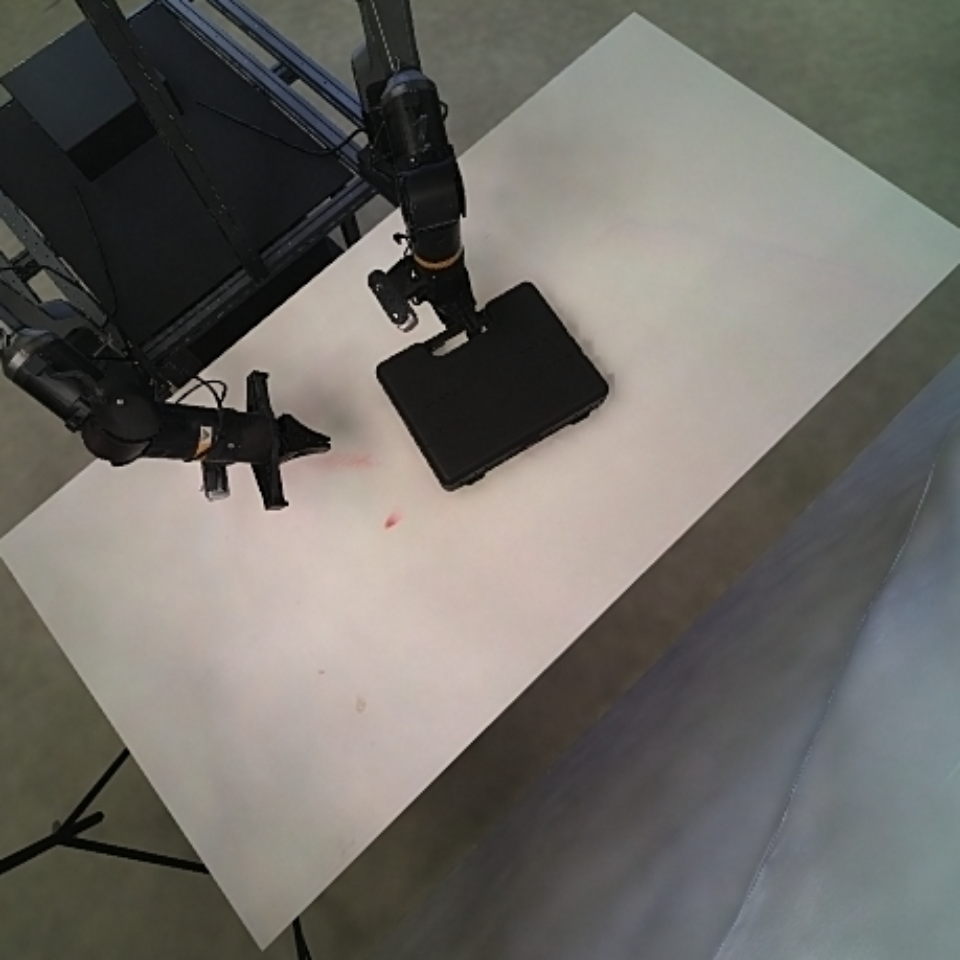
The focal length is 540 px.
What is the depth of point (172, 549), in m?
0.802
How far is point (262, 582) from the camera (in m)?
0.776
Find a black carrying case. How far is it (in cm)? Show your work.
Location: (494, 423)
Opposite edges: (410, 433), (572, 338)
Size in pixels = √((572 - 410)² + (433 - 338)²) = 188 px
True size ≈ 26.6 cm
Depth = focal length × true size / size in pixels = 540 × 26.6 / 188 = 76.4 cm
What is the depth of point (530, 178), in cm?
90.7
